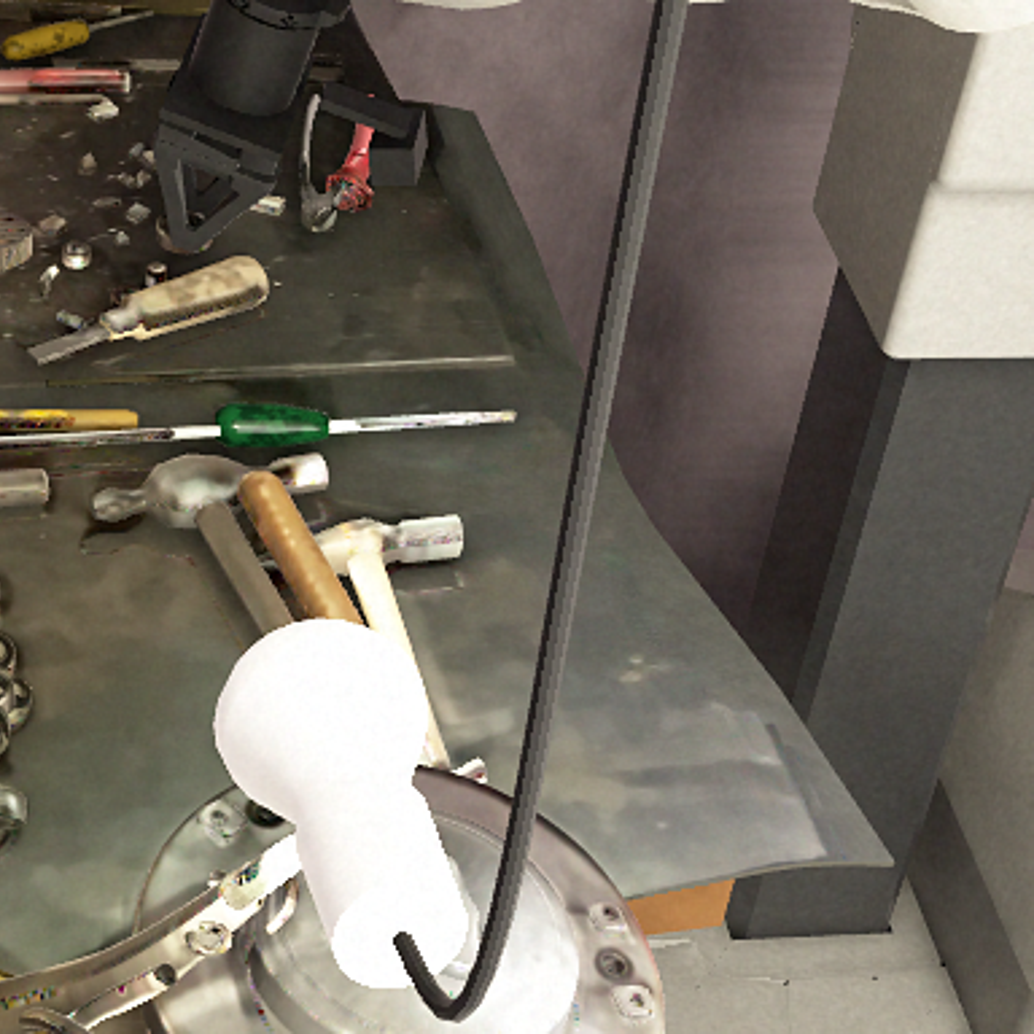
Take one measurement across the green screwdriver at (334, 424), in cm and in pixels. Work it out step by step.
True span ≈ 13.5 cm
Edges: (213, 424), (465, 424)
Span in the image = 465 - 213 = 252 px
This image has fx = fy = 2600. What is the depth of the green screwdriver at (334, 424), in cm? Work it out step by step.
Depth = focal length · true span / span in the image = 2600 · 13.5 / 252 = 139.3 cm
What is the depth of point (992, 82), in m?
1.382
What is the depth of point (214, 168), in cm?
134.7
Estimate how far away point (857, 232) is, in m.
1.549
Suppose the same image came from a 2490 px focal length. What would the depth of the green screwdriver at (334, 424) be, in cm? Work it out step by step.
Depth = focal length · true span / span in the image = 2490 · 13.5 / 252 = 133.4 cm
